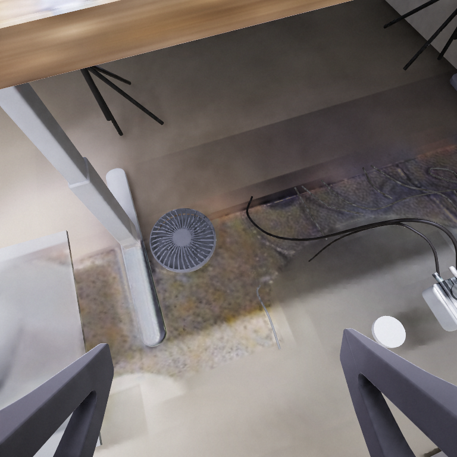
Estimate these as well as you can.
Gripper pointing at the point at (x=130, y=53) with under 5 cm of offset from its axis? No.
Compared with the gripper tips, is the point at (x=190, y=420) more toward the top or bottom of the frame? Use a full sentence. The point at (x=190, y=420) is nearer the bottom of the frame than the gripper tips.
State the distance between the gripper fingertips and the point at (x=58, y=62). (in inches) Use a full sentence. The Euclidean distance from the gripper fingertips to the point at (x=58, y=62) is 5.6 in.
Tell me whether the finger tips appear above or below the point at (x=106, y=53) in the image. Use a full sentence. The finger tips appear below the point at (x=106, y=53) in the image.
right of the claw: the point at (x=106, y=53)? No.
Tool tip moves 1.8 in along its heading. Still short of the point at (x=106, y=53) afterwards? Yes.
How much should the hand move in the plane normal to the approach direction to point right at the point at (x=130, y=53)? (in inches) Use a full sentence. The gripper should go 1.7 in to the left and 4.1 in up.
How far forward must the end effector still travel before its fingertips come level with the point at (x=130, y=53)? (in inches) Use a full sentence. Along where the gripper points, the separation between its tips and the point at (x=130, y=53) is 3.1 in.
